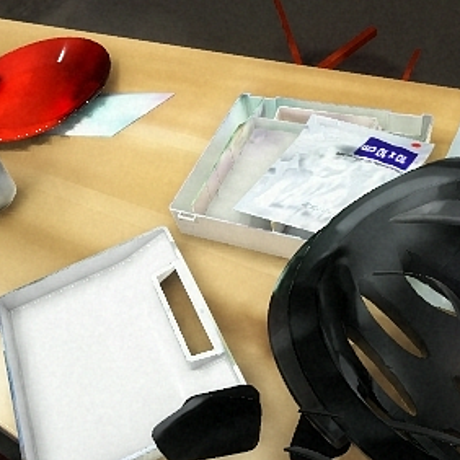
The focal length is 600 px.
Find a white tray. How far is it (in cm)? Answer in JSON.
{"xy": [119, 322], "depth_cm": 60.4}
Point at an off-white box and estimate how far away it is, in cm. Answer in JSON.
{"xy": [243, 116], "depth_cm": 75.0}
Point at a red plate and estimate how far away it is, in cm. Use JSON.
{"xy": [46, 90], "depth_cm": 93.0}
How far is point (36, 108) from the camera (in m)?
0.90
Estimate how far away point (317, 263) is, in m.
0.43
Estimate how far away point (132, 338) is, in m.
0.59
